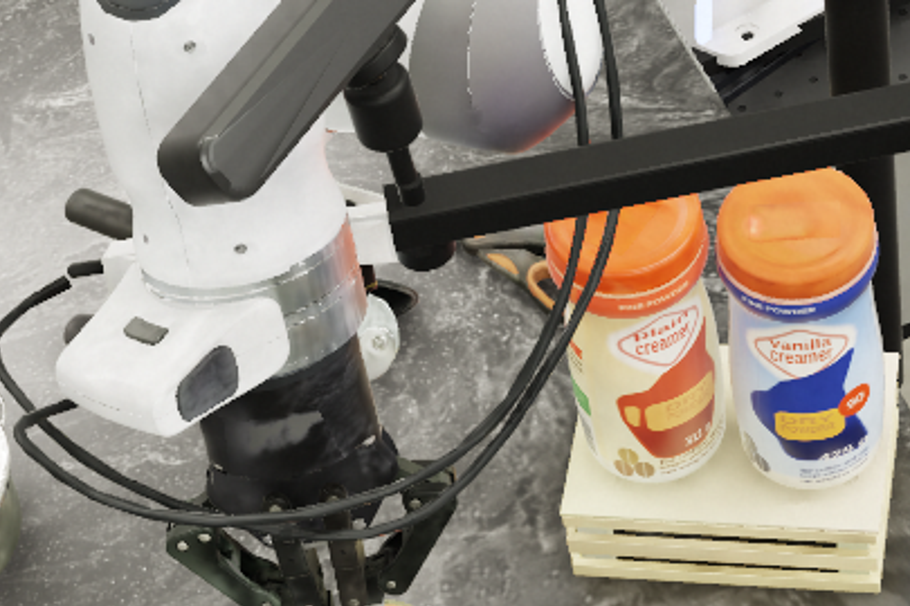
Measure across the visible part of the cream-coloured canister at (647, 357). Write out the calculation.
Actual size: about 7.4 cm
Endpoints: (569, 366), (720, 350)
Apparent size = sqrt((720 - 569)^2 + (366 - 350)^2) = 152 px
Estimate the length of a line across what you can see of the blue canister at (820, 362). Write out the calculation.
Actual size: about 7.4 cm
Endpoints: (730, 369), (884, 358)
Apparent size = sqrt((884 - 730)^2 + (369 - 358)^2) = 154 px
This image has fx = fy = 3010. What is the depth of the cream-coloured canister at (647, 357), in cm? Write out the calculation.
Depth = focal length * actual size / apparent size = 3010 * 7.4 / 152 = 146.5 cm
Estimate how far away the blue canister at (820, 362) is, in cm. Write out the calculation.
Depth = focal length * actual size / apparent size = 3010 * 7.4 / 154 = 144.6 cm
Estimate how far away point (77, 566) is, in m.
1.589
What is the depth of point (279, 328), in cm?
120.4
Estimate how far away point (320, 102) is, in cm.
107.1
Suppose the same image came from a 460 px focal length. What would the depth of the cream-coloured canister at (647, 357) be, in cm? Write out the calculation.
Depth = focal length * actual size / apparent size = 460 * 7.4 / 152 = 22.4 cm
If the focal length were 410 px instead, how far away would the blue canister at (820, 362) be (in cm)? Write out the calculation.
Depth = focal length * actual size / apparent size = 410 * 7.4 / 154 = 19.7 cm
